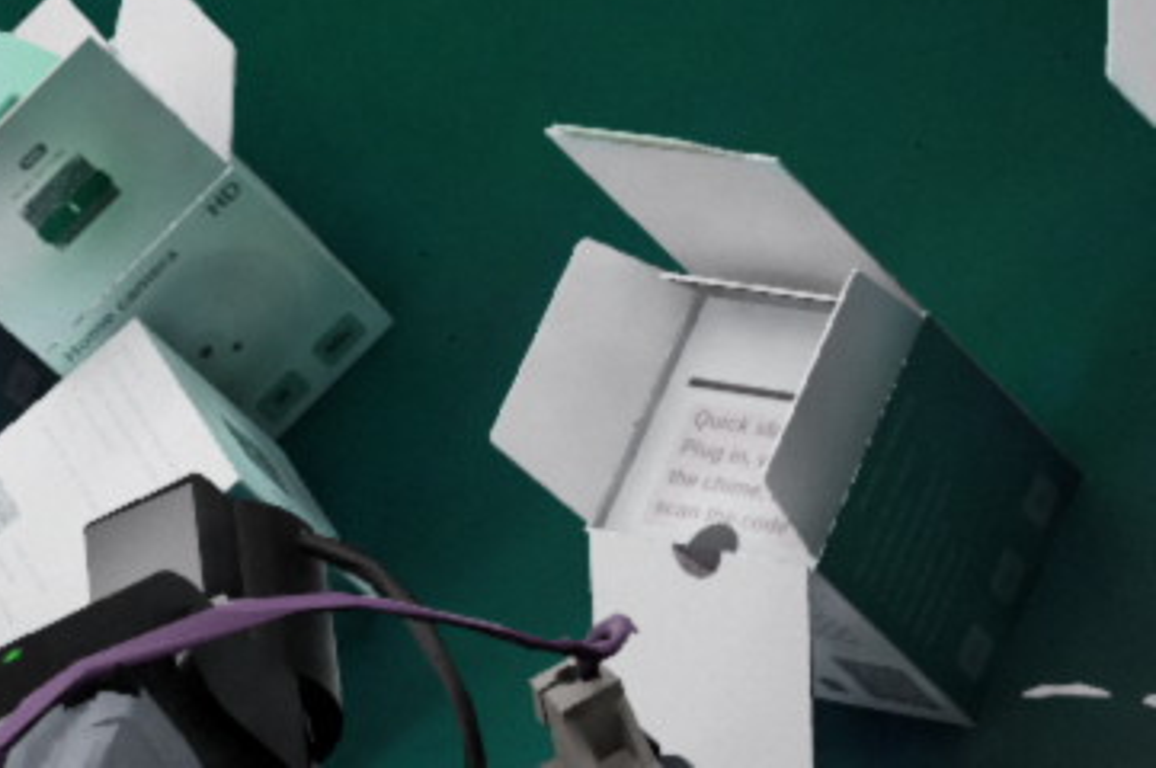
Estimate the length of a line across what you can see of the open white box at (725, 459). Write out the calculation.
True size ~ 17.9 cm
Opposite edges: (557, 286), (979, 721)
Size in the image = sqrt((979 - 557)**2 + (721 - 286)**2) = 606 px
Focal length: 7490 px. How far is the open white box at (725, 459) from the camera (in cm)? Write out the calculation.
Depth = focal length * true size / size in the image = 7490 * 17.9 / 606 = 221.2 cm
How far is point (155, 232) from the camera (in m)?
2.382
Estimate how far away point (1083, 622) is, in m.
2.218
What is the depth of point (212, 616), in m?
1.905
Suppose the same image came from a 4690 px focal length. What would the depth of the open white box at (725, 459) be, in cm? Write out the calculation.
Depth = focal length * true size / size in the image = 4690 * 17.9 / 606 = 138.5 cm
